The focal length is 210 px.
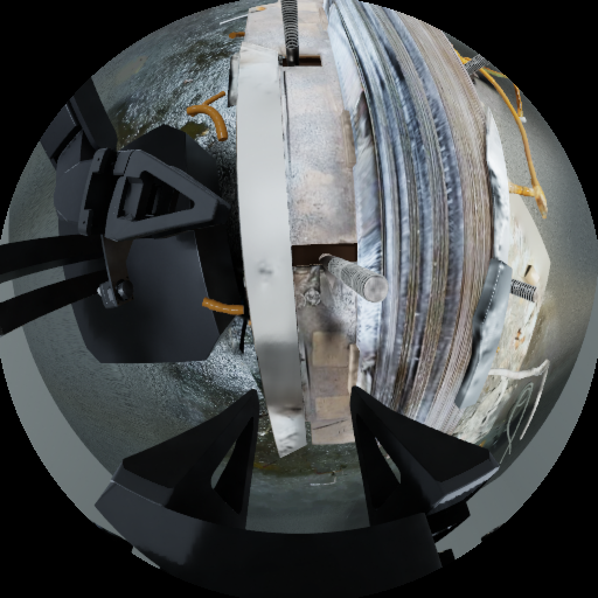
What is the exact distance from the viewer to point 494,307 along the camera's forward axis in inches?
2.68

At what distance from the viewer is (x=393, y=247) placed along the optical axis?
99 mm

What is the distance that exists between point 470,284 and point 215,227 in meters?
0.548

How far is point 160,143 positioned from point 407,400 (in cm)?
61.7

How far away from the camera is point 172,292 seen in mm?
416

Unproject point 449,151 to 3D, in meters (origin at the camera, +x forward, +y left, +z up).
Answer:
(0.061, -0.069, 0.068)

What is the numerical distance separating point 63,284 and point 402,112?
1.811 ft

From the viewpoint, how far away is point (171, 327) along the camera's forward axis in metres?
0.439

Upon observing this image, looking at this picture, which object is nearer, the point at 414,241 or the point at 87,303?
the point at 414,241

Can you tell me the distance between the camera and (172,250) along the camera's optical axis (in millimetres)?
391

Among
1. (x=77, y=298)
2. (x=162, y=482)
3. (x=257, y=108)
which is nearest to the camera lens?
(x=162, y=482)

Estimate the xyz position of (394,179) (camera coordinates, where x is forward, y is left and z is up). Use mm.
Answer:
(89, -50, 62)

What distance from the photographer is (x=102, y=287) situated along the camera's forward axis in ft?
0.441

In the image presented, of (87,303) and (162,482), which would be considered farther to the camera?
(87,303)

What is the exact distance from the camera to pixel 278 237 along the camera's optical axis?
0.459ft

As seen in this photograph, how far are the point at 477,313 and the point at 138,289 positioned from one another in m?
0.589

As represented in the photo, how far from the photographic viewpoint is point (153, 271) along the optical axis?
0.402m
